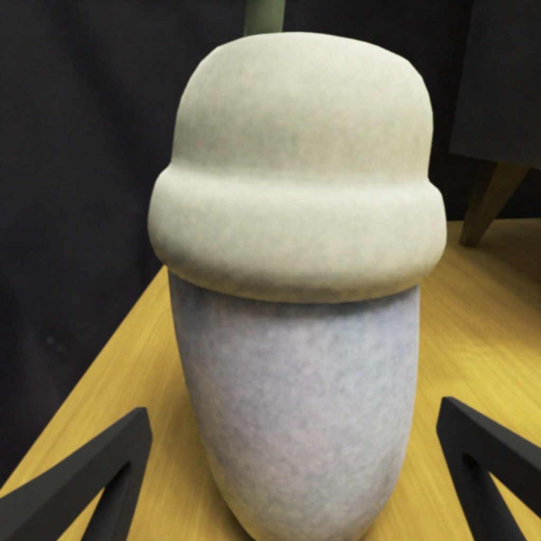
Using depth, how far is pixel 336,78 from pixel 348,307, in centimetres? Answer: 6.1 cm
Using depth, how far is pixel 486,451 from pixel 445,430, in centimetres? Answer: 2.0 cm
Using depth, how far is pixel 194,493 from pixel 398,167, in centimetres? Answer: 16.6 cm
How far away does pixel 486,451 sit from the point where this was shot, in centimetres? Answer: 8.0 cm
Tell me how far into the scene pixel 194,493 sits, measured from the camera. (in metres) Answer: 0.162 m
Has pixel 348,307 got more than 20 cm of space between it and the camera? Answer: no
